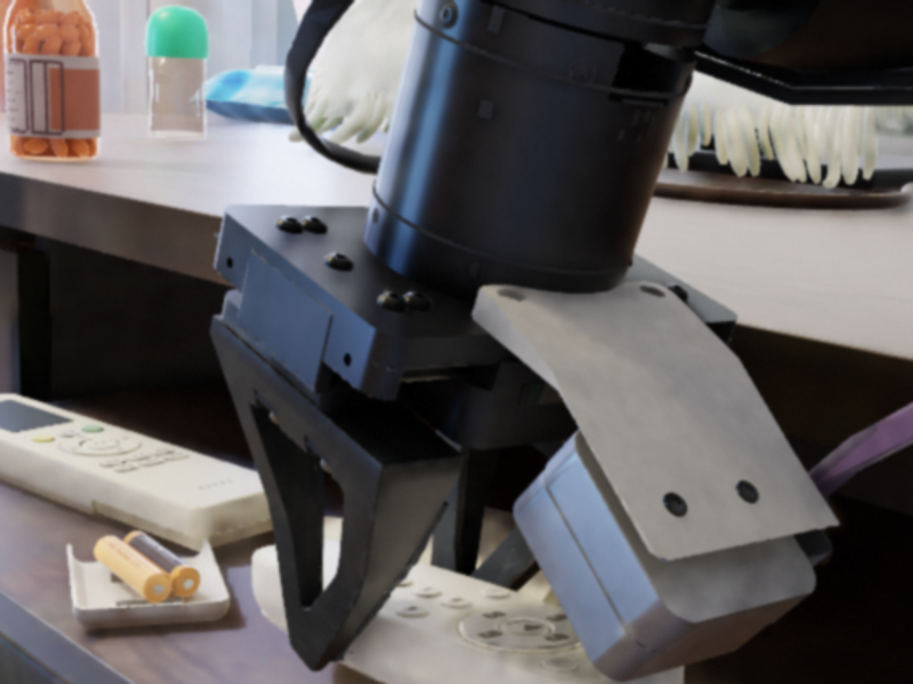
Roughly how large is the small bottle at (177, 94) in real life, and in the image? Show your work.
Real size ≈ 5.1 cm
Opposite edges: (177, 58), (177, 140)
Size in pixels = 140 − 58 = 82 px
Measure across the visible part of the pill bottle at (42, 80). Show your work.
Real size ≈ 4.6 cm
Opposite edges: (5, 81), (99, 79)
Size in pixels = √((99 − 5)² + (81 − 79)²) = 94 px
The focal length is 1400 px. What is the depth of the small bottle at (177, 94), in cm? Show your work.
Depth = focal length × real size ÷ size in pixels = 1400 × 5.1 ÷ 82 = 87.1 cm
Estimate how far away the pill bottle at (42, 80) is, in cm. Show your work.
Depth = focal length × real size ÷ size in pixels = 1400 × 4.6 ÷ 94 = 68.5 cm
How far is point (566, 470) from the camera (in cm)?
25.0
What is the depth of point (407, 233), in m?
0.281
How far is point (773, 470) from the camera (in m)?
0.267
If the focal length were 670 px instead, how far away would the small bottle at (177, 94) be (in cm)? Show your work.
Depth = focal length × real size ÷ size in pixels = 670 × 5.1 ÷ 82 = 41.7 cm
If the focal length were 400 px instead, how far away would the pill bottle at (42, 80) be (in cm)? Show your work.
Depth = focal length × real size ÷ size in pixels = 400 × 4.6 ÷ 94 = 19.6 cm
